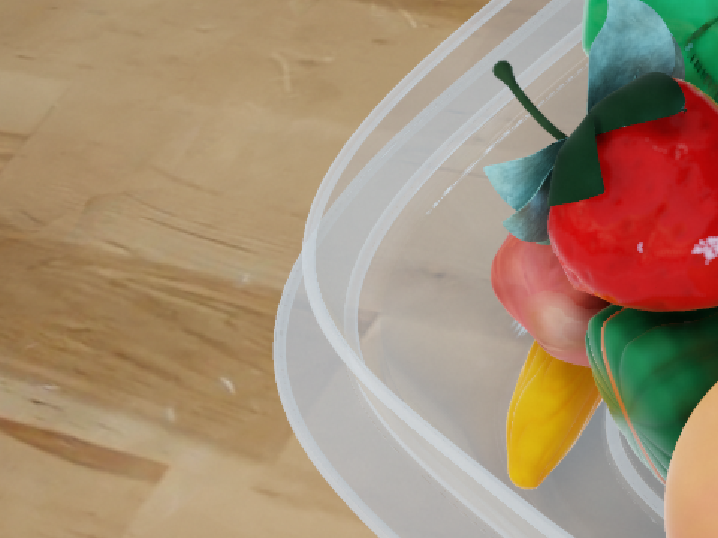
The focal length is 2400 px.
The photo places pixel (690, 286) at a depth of 35.5cm.
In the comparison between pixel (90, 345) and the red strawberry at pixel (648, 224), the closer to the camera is the red strawberry at pixel (648, 224).
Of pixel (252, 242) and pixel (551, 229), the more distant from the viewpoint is pixel (252, 242).
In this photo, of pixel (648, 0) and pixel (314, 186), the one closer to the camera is pixel (648, 0).
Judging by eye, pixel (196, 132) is 52.0cm from the camera.
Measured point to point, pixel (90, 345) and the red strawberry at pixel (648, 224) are 16.5cm apart.
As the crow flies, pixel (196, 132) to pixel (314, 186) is 4.1cm.
